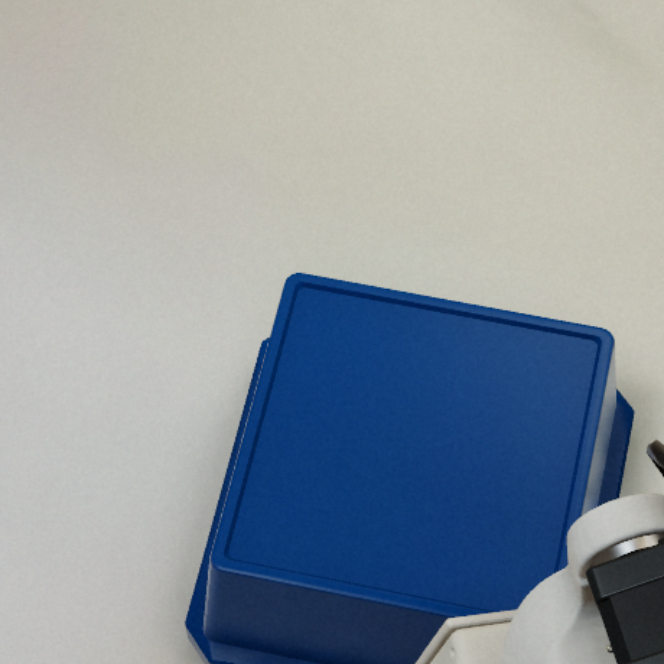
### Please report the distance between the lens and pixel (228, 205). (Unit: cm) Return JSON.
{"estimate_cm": 72.7}

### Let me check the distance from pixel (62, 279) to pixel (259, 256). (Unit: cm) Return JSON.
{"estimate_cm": 6.2}

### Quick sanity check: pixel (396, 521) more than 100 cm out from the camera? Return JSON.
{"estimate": false}

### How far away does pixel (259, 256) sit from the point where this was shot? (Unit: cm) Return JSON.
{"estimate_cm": 71.7}

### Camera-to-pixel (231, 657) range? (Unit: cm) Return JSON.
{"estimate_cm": 63.8}

